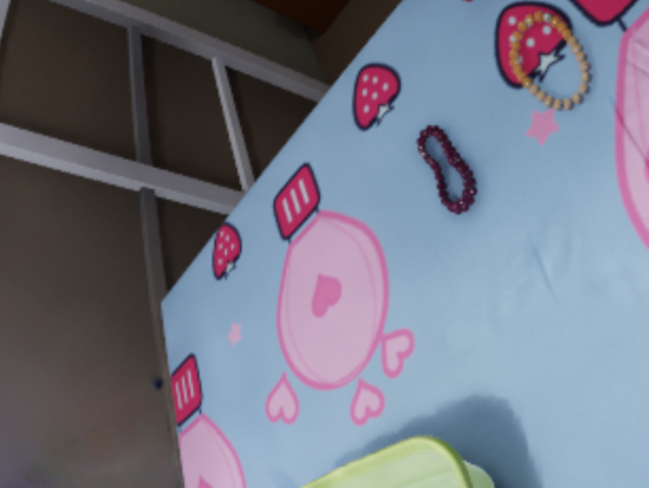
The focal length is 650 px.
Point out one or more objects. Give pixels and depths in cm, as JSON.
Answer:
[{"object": "dark purple bead bracelet", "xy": [467, 194], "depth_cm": 43.4}]

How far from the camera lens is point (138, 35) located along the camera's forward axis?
4.543ft

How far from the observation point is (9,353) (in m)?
0.753

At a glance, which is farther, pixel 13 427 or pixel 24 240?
pixel 24 240

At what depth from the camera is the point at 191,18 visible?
1.622 m

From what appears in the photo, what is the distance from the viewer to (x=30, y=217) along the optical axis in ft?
2.977

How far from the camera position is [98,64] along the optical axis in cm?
124.8

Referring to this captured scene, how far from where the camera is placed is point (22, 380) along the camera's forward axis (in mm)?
741

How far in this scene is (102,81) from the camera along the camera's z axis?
4.009 ft

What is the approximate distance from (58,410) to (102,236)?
1.045ft

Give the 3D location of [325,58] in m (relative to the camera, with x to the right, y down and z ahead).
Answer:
(0.004, -0.557, 1.896)

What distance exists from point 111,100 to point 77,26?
241mm

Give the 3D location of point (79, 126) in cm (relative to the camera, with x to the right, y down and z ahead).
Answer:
(-44.2, -20.9, 109.9)

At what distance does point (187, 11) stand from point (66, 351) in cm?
112.2

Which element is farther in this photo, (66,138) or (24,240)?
(66,138)

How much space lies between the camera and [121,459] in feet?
2.502

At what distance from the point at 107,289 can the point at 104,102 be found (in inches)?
17.47
